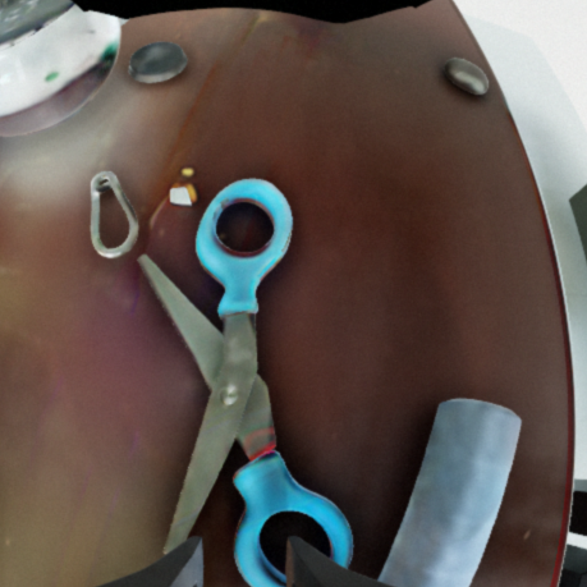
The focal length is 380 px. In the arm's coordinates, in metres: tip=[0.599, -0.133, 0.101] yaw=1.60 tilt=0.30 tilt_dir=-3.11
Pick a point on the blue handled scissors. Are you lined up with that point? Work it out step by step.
Blue handled scissors: at (226, 381)
Going straight down, the gripper lands at: (244, 549)
Gap right in the picture ≈ -0.004 m
Gap up in the picture ≈ 0.052 m
Picture right, in the arm's axes = (cos(yaw), sin(yaw)) = (cos(1.60), sin(1.60)) = (-0.029, 1.000)
Picture up, in the arm's axes = (-sin(yaw), cos(yaw)) = (-1.000, -0.029)
Move = gap right × picture right + gap up × picture up = -0.004 × (-0.029, 1.000) + 0.052 × (-1.000, -0.029) = (-0.052, -0.006) m
New position = tip + move = (0.599, -0.133) + (-0.052, -0.006) = (0.547, -0.139) m
Length of the move = √((-0.052)² + (-0.006)²) = 0.052 m
Lined up (within 0.02 m)? 0.052 ≥ 0.02, so no
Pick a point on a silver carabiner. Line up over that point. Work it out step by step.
Silver carabiner: at (133, 229)
Going straight down, the gripper lands at: (244, 549)
Gap right in the picture ≈ -0.040 m
Gap up in the picture ≈ 0.107 m
Picture right, in the arm's axes = (cos(yaw), sin(yaw)) = (cos(1.60), sin(1.60)) = (-0.029, 1.000)
Picture up, in the arm's axes = (-sin(yaw), cos(yaw)) = (-1.000, -0.029)
Move = gap right × picture right + gap up × picture up = -0.040 × (-0.029, 1.000) + 0.107 × (-1.000, -0.029) = (-0.106, -0.043) m
New position = tip + move = (0.599, -0.133) + (-0.106, -0.043) = (0.493, -0.176) m
Length of the move = √((-0.106)² + (-0.043)²) = 0.114 m
Already lined up (within 0.02 m)? 0.114 ≥ 0.02, so no
